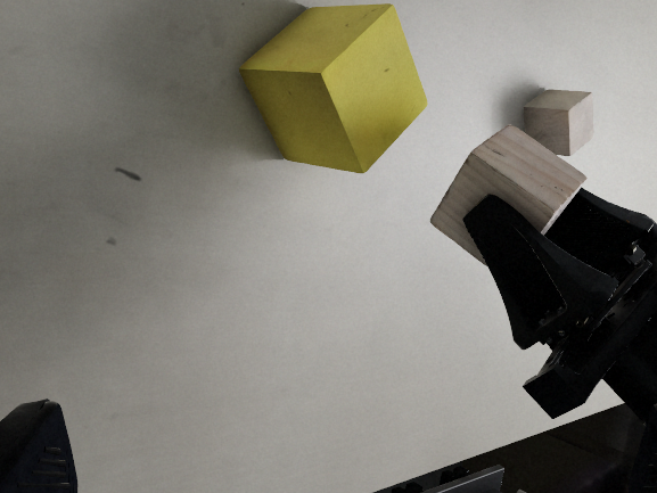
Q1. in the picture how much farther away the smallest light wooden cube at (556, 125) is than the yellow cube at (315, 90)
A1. 220 millimetres

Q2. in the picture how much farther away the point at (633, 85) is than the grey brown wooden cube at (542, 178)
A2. 358 millimetres

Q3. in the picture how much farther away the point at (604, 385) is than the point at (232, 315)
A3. 430 millimetres

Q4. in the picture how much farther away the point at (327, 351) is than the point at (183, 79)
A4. 117 millimetres

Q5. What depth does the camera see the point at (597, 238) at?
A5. 370 millimetres

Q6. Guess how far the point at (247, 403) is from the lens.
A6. 405 millimetres

